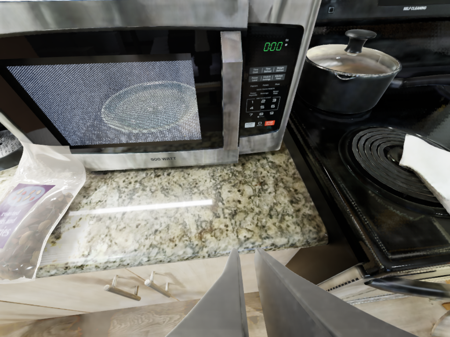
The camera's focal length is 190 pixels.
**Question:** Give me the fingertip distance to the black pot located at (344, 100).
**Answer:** 0.44 m

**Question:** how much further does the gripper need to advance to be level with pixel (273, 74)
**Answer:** 0.27 m

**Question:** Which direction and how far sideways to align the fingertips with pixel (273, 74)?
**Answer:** Right: 0.06 m

